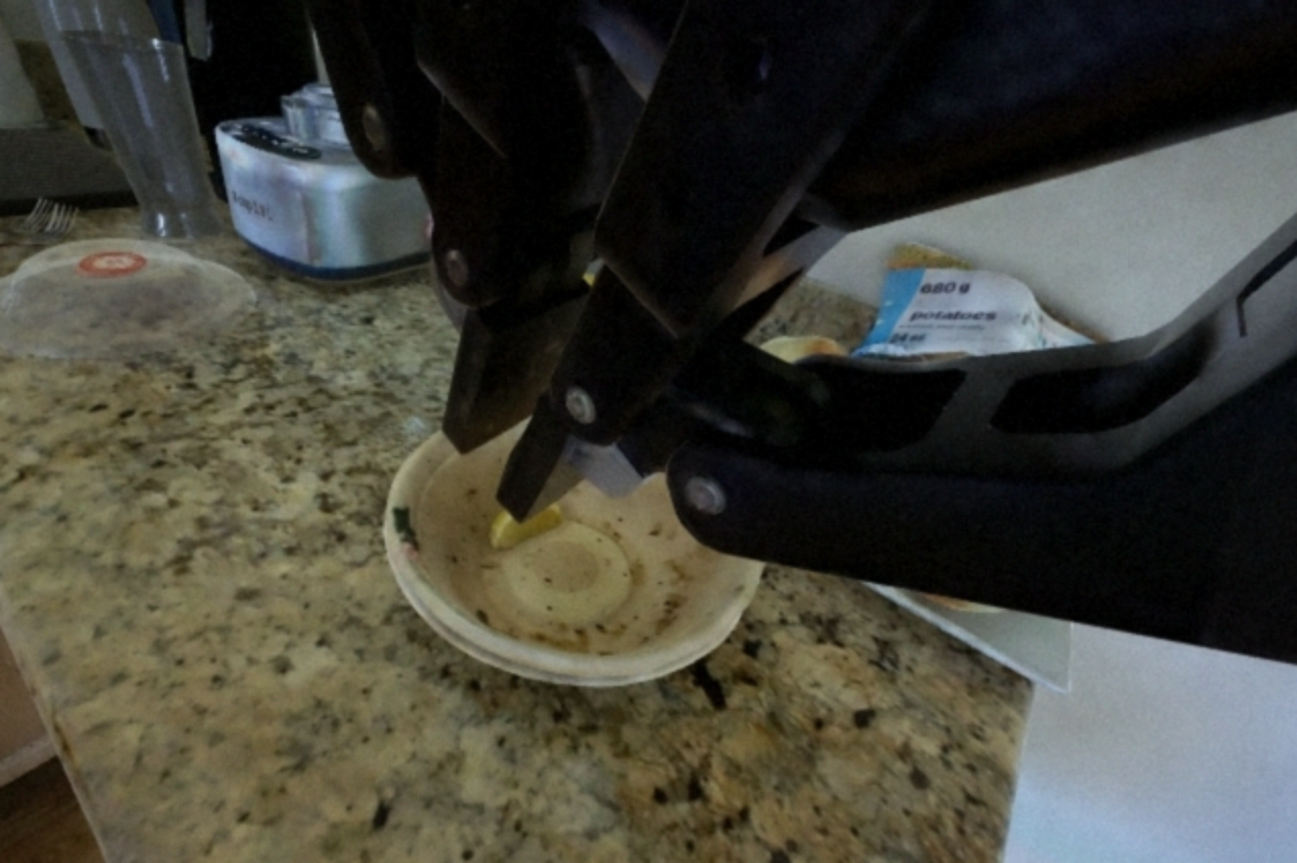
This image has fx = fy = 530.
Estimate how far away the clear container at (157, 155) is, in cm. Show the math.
True size ~ 9.5 cm
Edges: (110, 144), (193, 107)
Size in pixels = sqrt((193 - 110)**2 + (144 - 107)**2) = 91 px
Distance = focal length * true size / size in pixels = 530 * 9.5 / 91 = 55.3 cm
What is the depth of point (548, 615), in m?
0.302
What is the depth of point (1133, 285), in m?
0.412
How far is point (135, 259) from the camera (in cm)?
49.4
